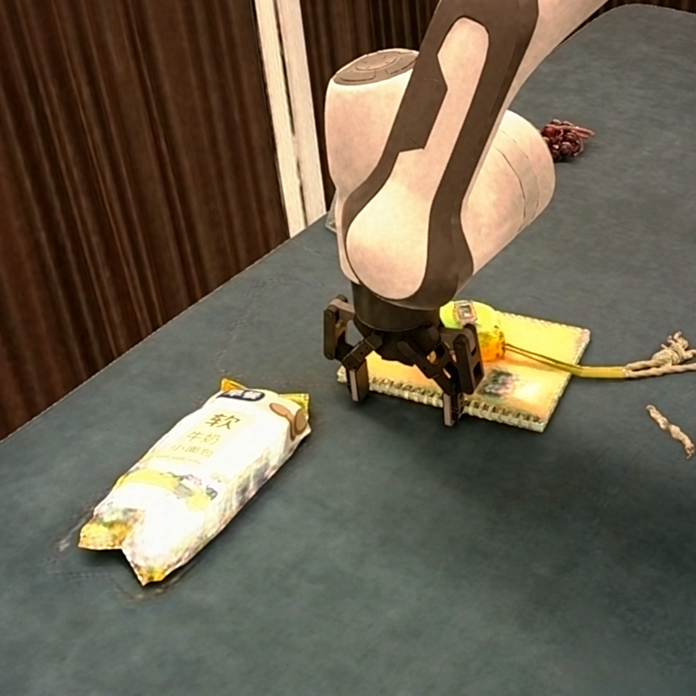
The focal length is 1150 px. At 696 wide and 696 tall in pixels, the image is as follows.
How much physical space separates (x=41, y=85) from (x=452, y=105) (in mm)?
910

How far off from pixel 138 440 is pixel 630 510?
44.4cm

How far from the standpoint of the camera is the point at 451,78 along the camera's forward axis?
2.270 ft

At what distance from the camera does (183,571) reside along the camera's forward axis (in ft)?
3.059

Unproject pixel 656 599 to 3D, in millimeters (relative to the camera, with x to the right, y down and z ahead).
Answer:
(232, 189, 866)

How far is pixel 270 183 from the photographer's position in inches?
71.79

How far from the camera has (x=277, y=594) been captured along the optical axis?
0.904 meters

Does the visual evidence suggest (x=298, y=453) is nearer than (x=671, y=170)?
Yes

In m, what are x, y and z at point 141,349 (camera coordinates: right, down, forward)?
(-0.211, 0.001, 1.177)

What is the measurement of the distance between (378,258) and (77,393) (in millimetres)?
467

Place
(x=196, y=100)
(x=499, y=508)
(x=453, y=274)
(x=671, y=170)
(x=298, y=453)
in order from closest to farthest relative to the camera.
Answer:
(x=453, y=274)
(x=499, y=508)
(x=298, y=453)
(x=671, y=170)
(x=196, y=100)

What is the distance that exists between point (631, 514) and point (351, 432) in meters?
0.260

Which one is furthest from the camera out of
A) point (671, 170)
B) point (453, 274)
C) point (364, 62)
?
point (671, 170)

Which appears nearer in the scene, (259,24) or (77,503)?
(77,503)

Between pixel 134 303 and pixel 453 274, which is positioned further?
pixel 134 303

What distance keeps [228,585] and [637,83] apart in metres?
0.962

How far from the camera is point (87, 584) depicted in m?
0.931

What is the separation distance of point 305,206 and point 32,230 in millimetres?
495

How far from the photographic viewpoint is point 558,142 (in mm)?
1400

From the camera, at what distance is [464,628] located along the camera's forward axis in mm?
861

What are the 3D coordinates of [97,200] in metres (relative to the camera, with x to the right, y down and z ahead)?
(-0.347, -0.205, 1.599)

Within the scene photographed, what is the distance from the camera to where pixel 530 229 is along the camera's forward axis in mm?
1287

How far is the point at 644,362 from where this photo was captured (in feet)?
3.532
